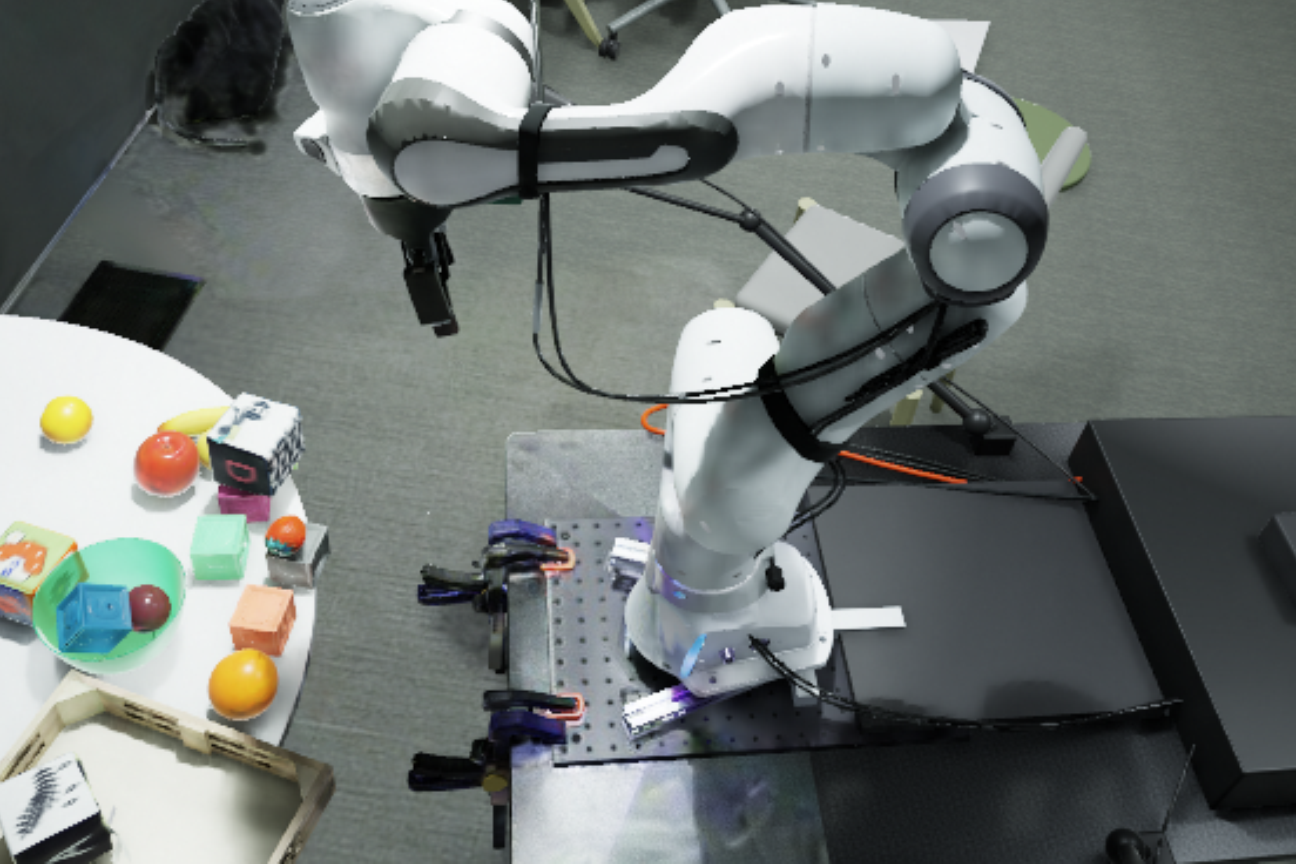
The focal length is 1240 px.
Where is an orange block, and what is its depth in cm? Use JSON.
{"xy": [252, 616], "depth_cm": 137.2}
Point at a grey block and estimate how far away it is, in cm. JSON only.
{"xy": [292, 574], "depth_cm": 144.8}
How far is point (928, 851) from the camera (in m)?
1.280
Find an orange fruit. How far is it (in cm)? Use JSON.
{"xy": [247, 684], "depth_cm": 130.0}
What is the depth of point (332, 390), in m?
2.630
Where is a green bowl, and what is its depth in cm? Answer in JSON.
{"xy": [123, 552], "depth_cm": 139.4}
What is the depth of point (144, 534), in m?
1.487
